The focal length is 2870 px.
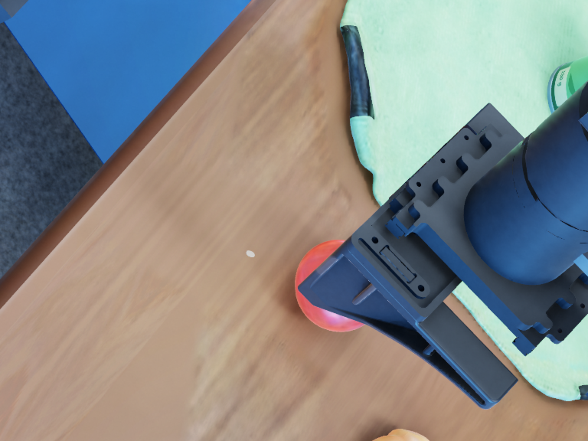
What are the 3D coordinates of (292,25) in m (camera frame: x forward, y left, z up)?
(1.463, 0.001, 0.099)

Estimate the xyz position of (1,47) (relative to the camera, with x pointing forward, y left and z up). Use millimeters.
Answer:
(2209, 225, 133)

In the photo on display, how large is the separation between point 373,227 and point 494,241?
0.056 m

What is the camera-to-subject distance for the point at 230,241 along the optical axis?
140.9cm

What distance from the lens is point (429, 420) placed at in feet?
4.801

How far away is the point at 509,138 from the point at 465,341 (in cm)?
10.1

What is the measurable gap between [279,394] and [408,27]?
223mm

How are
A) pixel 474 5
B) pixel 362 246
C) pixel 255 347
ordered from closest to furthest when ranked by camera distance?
pixel 362 246
pixel 255 347
pixel 474 5

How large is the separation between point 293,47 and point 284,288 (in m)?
0.127

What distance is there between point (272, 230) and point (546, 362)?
185 mm

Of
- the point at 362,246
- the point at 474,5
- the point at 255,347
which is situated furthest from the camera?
the point at 474,5

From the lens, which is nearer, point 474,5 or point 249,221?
point 249,221

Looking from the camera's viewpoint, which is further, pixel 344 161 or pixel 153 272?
pixel 344 161

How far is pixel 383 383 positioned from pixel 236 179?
0.425ft

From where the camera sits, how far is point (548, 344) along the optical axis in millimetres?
1523

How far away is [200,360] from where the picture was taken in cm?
138.2

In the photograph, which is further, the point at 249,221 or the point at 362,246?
the point at 249,221

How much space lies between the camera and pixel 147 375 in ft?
4.465

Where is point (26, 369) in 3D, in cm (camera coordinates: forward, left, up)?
(132.0, 12.3, -6.8)

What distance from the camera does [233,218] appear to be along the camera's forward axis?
1413 millimetres

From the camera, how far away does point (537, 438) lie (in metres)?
1.507

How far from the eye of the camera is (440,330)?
1300 mm

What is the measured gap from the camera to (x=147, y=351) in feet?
4.475
